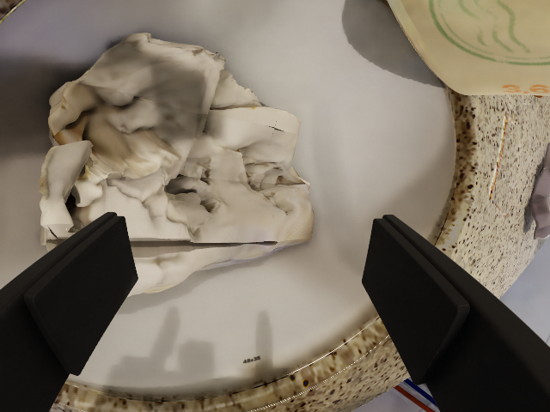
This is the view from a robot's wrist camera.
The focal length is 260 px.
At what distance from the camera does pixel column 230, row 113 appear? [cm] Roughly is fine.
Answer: About 21 cm from the camera.
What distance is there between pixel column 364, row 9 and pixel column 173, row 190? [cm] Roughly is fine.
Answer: About 23 cm, straight-line.
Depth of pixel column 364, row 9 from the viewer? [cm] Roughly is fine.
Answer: It's roughly 17 cm from the lens.
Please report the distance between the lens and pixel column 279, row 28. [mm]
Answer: Close to 203 mm.
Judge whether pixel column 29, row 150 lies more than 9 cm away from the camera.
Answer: Yes
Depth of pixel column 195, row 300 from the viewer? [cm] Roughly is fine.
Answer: Around 24 cm.
